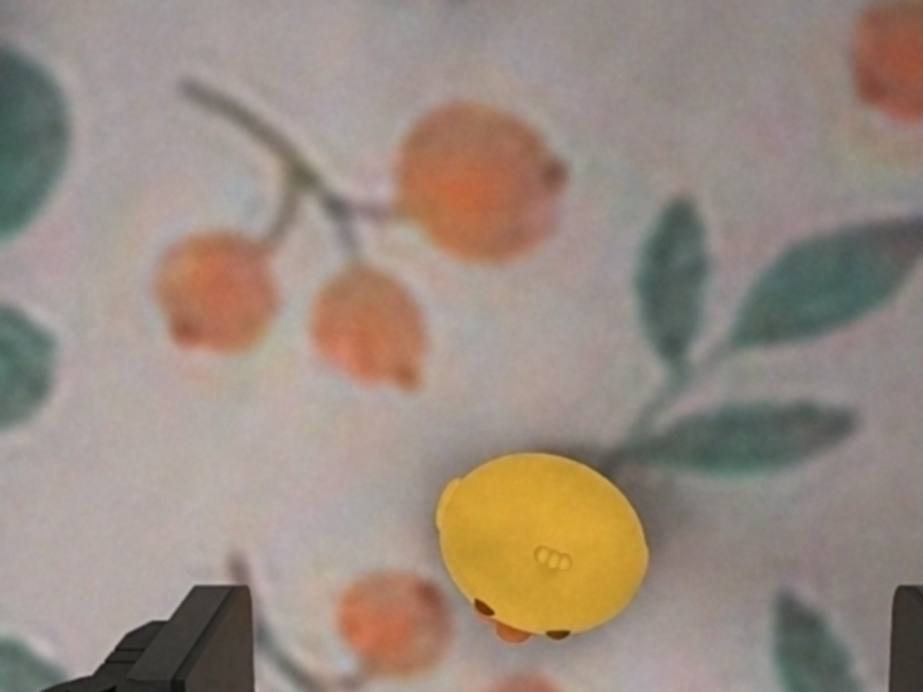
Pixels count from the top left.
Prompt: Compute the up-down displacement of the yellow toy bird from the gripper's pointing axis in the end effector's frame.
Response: 0.6 cm up

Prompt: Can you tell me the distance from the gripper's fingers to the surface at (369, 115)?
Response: approximately 10.6 cm

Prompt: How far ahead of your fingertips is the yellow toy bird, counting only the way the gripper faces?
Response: approximately 3.6 cm

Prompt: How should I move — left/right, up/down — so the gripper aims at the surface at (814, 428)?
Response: 4.8 cm to the right; 1.6 cm up

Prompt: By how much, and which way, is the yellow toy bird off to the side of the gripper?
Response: 0.5 cm to the left

